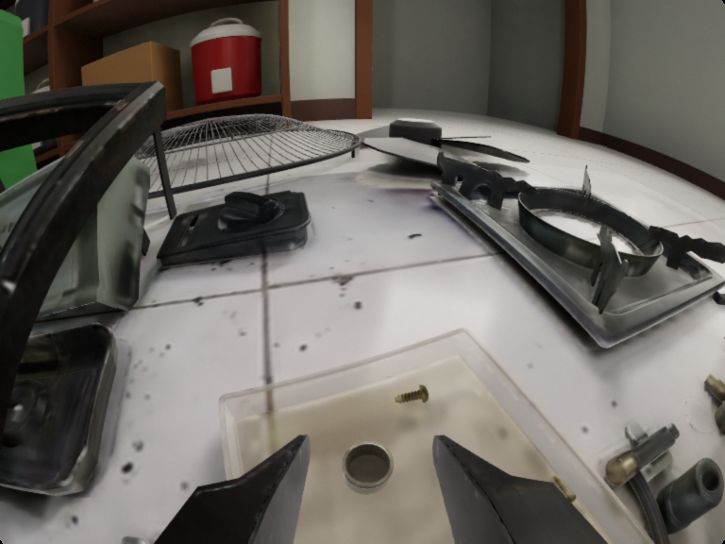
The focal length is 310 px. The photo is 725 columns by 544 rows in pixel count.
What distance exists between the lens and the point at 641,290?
0.486 feet

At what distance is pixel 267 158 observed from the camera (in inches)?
18.24

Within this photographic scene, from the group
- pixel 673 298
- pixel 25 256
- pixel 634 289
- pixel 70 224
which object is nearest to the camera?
pixel 25 256

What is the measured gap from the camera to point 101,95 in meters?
0.146

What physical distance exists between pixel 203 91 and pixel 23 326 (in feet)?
3.138

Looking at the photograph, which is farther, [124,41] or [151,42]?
[124,41]

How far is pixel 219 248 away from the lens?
177mm

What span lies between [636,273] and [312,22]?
128.9 cm

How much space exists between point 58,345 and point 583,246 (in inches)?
11.85

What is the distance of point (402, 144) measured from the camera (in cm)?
37.3

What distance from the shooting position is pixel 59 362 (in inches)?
3.68

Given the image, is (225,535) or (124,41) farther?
(124,41)

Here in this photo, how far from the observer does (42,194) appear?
0.078 m

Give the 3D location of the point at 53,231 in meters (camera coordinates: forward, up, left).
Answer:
(0.082, 0.016, 0.127)

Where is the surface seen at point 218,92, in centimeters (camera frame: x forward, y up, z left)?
(73.9, 52.9, 42.3)

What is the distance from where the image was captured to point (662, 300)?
0.118m

